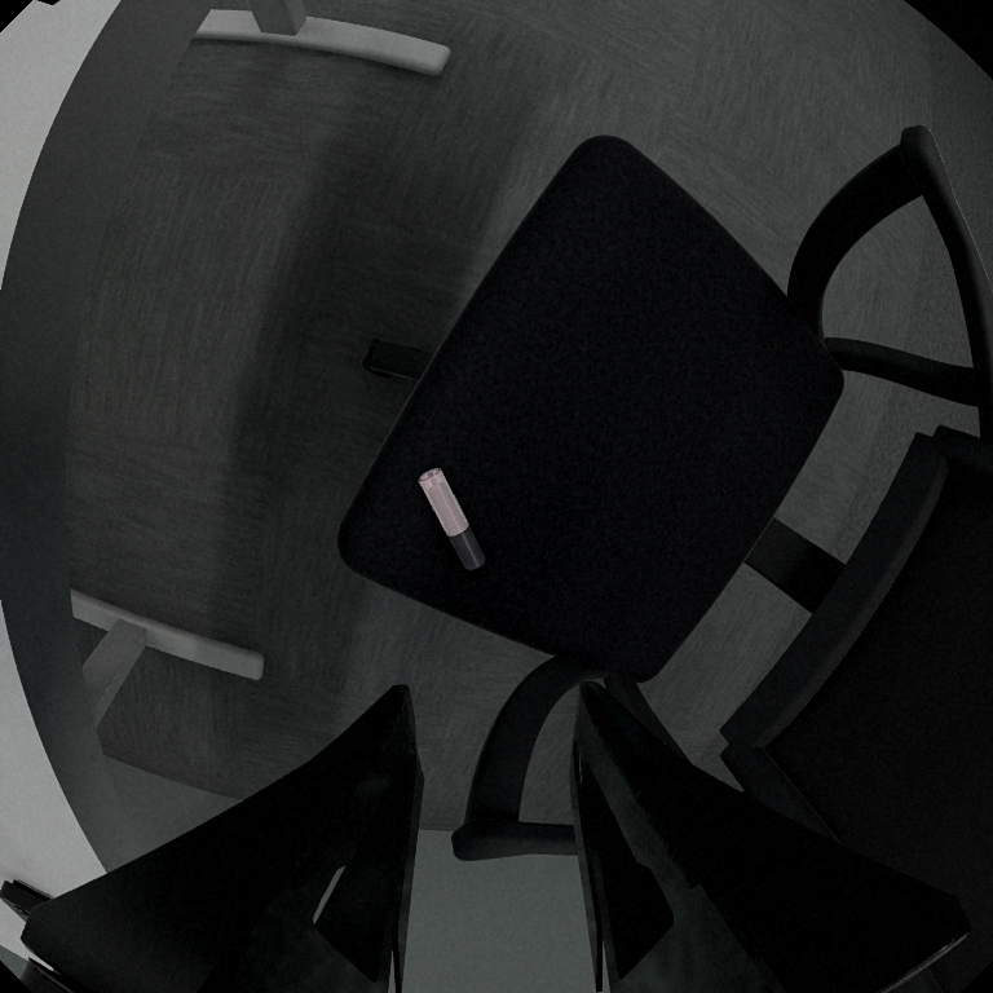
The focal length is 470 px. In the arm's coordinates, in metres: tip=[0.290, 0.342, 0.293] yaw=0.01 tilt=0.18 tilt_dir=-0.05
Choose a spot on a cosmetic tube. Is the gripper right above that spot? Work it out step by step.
Cosmetic tube: at (449, 504)
Spot straight below the gripper: (421, 429)
Error right in the picture ≈ 0.017 m
Error up in the picture ≈ -0.056 m
Picture right, in the arm's axes = (cos(yaw), sin(yaw)) = (cos(0.01), sin(0.01)) = (1.000, 0.010)
Picture up, in the arm's axes = (-sin(yaw), cos(yaw)) = (-0.010, 1.000)
Move = error right × picture right + error up × picture up = 0.017 × (1.000, 0.010) + (-0.056) × (-0.010, 1.000) = (0.018, -0.056) m
New position = tip + move = (0.290, 0.342) + (0.018, -0.056) = (0.308, 0.286) m
Distance to move = √(0.018² + (-0.056)²) = 0.059 m
Lined up (within 0.02 m)? 0.059 ≥ 0.02, so no
